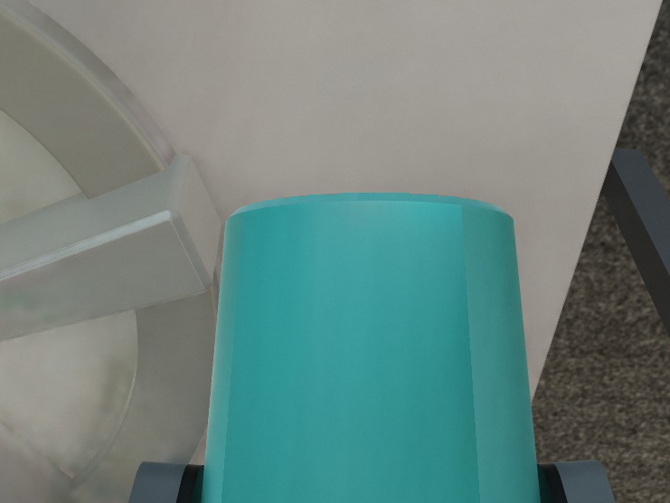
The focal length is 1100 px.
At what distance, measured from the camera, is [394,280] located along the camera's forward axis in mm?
108

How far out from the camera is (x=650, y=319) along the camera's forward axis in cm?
79.1

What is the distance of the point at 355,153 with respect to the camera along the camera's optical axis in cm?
17.5

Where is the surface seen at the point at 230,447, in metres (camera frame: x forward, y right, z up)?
(0.112, -0.011, -0.020)

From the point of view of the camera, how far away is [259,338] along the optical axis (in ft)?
0.365

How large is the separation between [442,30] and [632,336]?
671 millimetres

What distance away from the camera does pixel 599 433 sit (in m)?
0.842

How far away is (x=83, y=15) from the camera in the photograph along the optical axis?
0.535 ft

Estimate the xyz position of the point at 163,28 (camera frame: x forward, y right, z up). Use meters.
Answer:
(0.164, -0.026, 0.033)

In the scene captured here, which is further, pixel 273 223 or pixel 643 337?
pixel 643 337

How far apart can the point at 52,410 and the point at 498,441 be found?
11.1cm

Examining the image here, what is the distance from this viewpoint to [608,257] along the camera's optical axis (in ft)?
2.509

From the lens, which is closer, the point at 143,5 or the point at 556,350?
the point at 143,5

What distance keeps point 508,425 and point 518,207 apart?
0.074 meters

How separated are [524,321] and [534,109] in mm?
39

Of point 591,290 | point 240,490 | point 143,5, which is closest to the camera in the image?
point 240,490

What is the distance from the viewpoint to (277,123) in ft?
0.564

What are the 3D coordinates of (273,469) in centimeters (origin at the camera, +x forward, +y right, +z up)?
(10.7, -0.6, -2.1)

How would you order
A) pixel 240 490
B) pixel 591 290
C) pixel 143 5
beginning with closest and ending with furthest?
1. pixel 240 490
2. pixel 143 5
3. pixel 591 290

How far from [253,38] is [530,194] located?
0.051 m

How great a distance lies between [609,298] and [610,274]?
20mm

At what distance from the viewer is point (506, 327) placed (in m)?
0.114

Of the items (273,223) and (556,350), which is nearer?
(273,223)
